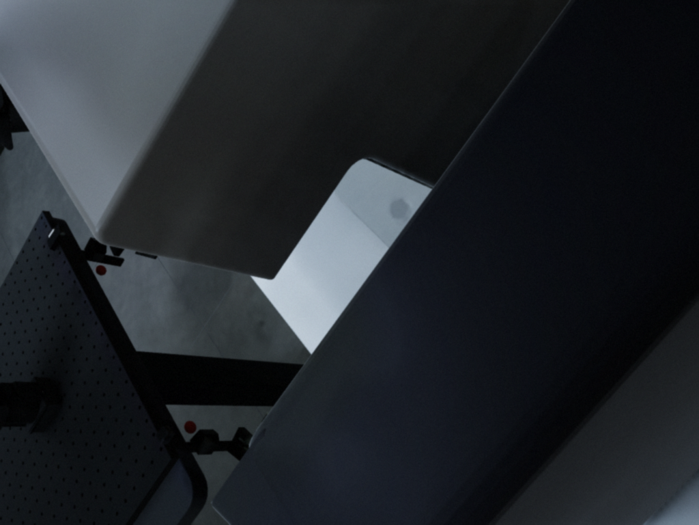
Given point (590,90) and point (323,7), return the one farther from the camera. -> point (323,7)
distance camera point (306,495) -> 0.301 m
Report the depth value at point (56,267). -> 1.204 m
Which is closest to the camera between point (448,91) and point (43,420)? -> point (448,91)
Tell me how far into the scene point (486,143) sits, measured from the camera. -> 0.275 m
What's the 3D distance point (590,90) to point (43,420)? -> 1.077 m
